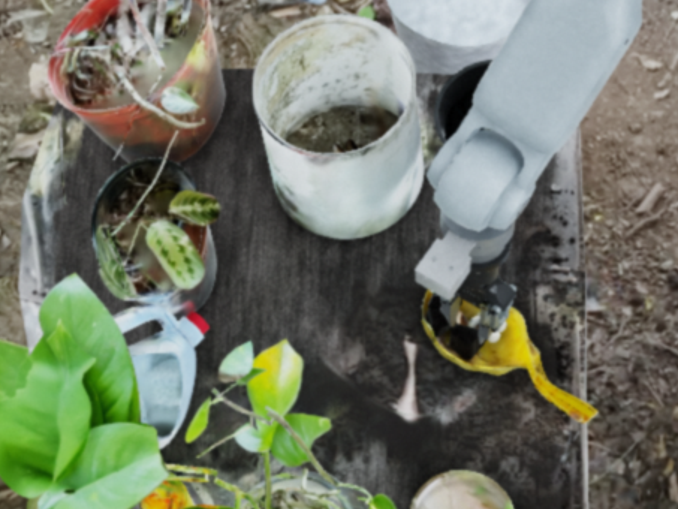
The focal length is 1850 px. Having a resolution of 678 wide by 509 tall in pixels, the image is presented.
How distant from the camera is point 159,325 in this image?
2.158 m

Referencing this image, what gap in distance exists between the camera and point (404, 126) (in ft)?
6.612

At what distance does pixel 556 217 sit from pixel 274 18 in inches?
43.03

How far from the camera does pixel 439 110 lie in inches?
83.74

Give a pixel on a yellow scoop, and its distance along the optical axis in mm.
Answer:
(518,357), 2064 mm

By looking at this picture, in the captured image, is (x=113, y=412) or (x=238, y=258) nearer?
(x=113, y=412)

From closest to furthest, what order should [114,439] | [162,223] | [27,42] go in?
[114,439] → [162,223] → [27,42]

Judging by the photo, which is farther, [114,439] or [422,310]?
[422,310]

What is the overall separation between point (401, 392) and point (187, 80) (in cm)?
43.2

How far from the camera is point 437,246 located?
1836 millimetres

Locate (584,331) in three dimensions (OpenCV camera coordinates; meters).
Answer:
(0.276, 0.087, 2.091)

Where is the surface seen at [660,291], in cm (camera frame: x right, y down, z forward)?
(49.0, 5.6, 283.7)

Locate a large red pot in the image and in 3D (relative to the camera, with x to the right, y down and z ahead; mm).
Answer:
(141, 93), at (-228, -186, 2139)

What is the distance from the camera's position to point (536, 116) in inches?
68.01

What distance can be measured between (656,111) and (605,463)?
0.616 meters

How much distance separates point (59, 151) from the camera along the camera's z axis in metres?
2.292

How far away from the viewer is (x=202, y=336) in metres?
2.100

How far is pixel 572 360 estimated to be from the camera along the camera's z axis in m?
2.078

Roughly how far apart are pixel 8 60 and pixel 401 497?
140.7cm

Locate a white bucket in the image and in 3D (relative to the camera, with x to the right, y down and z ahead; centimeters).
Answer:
(368, 102), at (3.6, -18.2, 222.6)
